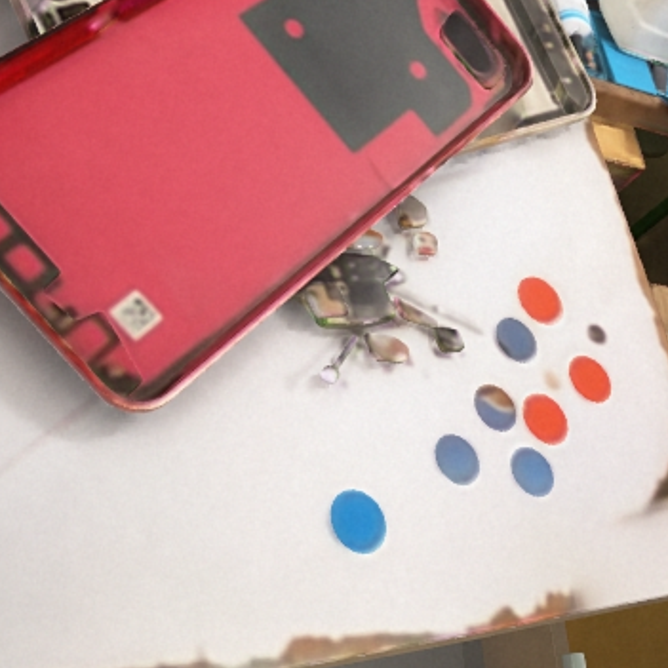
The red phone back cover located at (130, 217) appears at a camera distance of 22.5 cm.
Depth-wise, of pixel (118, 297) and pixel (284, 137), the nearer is pixel (118, 297).
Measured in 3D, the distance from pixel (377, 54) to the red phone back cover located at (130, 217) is 8.8 cm.
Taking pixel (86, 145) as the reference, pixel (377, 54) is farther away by 4.8 cm.
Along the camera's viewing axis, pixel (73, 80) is 22.9 cm out.
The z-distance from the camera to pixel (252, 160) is 24.4 cm.
